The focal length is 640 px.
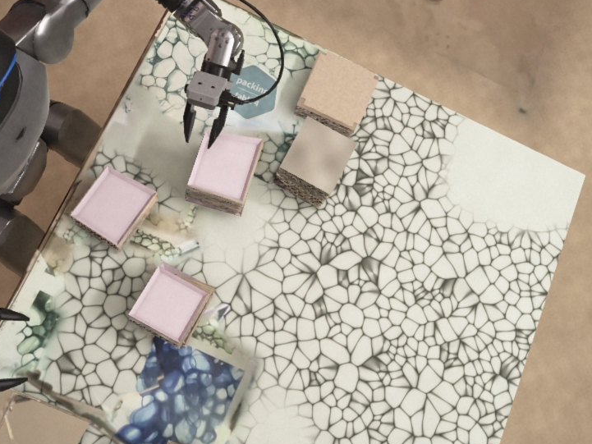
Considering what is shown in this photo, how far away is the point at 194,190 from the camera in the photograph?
108.0 centimetres

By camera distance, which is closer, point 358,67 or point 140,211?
point 140,211

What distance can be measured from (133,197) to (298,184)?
11.38 inches

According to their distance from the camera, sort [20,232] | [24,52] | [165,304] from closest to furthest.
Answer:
[24,52]
[165,304]
[20,232]

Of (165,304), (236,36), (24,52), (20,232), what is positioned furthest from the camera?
(20,232)

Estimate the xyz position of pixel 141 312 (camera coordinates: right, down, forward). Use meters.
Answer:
(-0.254, 0.148, 1.056)

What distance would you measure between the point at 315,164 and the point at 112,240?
371 mm

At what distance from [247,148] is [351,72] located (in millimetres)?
278

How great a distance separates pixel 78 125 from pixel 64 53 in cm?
37.3

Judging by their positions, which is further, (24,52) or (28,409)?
(28,409)

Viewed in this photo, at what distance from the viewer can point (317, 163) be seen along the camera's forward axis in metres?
1.109

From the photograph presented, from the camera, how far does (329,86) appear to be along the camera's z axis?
1220mm

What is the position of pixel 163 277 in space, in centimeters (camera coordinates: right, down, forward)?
(-22.2, 9.4, 107.9)

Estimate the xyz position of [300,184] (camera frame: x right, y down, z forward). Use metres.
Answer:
(0.009, -0.066, 1.131)

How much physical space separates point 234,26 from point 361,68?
333 millimetres

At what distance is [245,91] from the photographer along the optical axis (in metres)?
1.238

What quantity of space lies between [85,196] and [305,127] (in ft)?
1.301

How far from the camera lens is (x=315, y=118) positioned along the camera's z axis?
1.228 meters

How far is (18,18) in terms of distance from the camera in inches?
34.40

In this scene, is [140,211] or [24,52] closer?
[24,52]

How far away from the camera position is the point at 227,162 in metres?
1.095

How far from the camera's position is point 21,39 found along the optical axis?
2.817 feet

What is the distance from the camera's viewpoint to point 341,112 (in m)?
1.213
